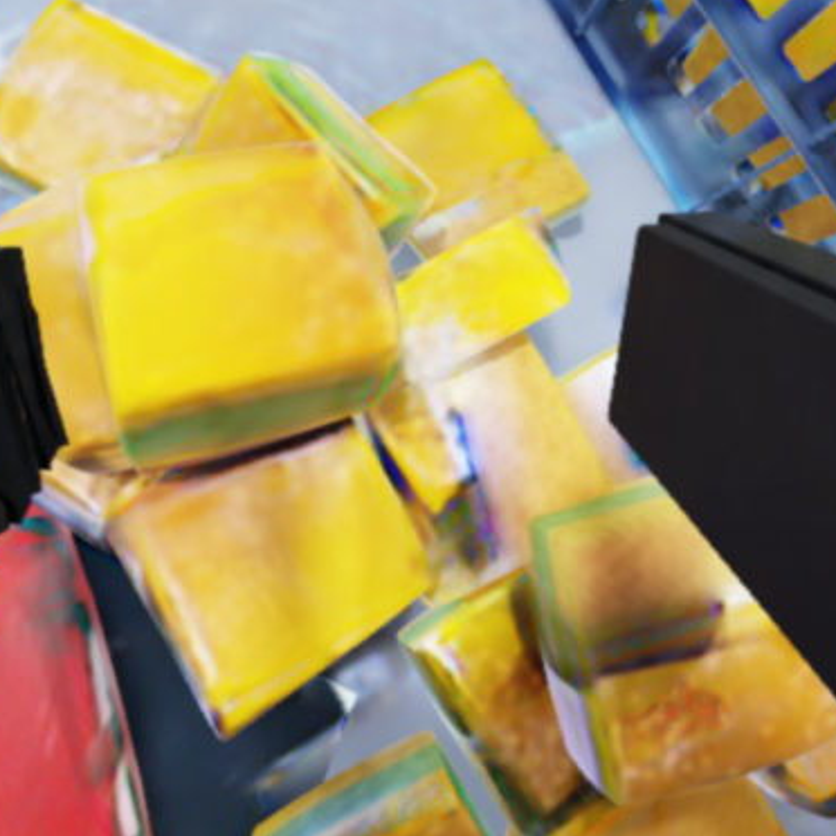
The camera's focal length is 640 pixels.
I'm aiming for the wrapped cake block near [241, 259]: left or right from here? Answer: Going by the photo, left.
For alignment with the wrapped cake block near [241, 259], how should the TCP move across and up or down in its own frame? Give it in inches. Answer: It's 0.8 in to the left and 0.4 in down in the gripper's frame.
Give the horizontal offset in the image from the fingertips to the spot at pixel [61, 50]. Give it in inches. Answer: Should be 3.9 in to the left.
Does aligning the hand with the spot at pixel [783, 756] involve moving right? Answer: yes
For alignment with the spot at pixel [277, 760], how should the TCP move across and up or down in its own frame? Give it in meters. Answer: To line the gripper up with the spot at pixel [277, 760] in its own frame, it should move 0.017 m to the left and 0.197 m down.
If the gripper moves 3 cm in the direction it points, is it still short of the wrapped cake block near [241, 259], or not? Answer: yes
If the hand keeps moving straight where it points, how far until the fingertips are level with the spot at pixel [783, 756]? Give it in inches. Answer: 1.6 in or so.
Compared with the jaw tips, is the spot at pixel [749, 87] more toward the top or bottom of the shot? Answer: The spot at pixel [749, 87] is nearer the top of the shot than the jaw tips.
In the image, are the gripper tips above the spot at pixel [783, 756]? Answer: Yes.
